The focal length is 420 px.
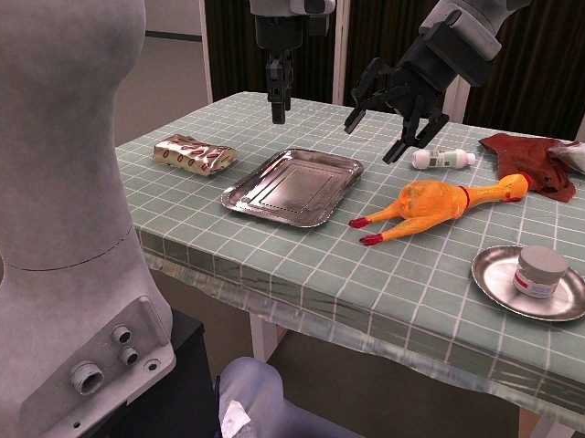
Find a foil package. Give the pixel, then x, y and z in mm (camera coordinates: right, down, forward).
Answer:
[181,155], at (-214, -123, 808)

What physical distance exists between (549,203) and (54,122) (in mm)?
733

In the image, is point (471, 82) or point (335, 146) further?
point (335, 146)

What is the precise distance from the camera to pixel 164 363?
422 millimetres

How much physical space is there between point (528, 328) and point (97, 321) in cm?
45.7

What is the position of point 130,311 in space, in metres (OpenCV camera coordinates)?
(-0.151, 0.087, 0.391)

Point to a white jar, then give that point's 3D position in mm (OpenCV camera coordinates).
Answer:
(525, 282), at (287, 78, 507)

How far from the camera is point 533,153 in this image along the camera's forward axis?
0.821 m

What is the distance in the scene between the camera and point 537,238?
61.7 cm

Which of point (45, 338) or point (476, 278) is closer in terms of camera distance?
point (45, 338)

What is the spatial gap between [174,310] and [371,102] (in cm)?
37.3

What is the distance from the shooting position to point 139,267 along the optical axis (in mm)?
409

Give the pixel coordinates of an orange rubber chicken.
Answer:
[422, 199]

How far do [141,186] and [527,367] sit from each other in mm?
660

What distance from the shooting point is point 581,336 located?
46.2 centimetres

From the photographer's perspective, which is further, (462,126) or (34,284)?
(462,126)

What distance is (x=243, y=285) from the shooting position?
0.591m

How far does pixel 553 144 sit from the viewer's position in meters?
0.866

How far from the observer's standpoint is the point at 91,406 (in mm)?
385

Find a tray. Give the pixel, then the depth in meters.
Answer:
(292,174), 0.797 meters

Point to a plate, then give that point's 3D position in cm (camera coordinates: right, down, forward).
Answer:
(570, 292), at (35.2, 9.3, 51.8)

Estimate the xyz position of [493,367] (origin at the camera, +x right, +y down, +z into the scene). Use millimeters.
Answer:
(222, 164, 455)
